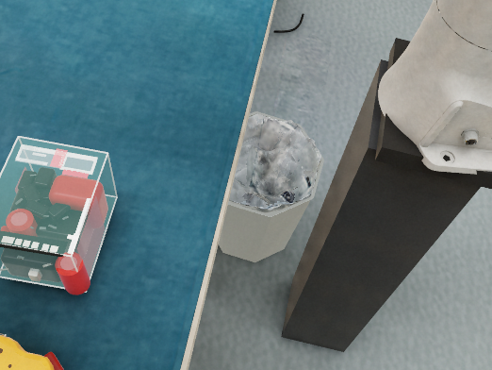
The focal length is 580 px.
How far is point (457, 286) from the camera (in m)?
1.381
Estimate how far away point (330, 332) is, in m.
1.176
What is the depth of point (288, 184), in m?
1.258
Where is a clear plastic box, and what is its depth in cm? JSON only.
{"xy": [61, 205], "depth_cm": 47.7}
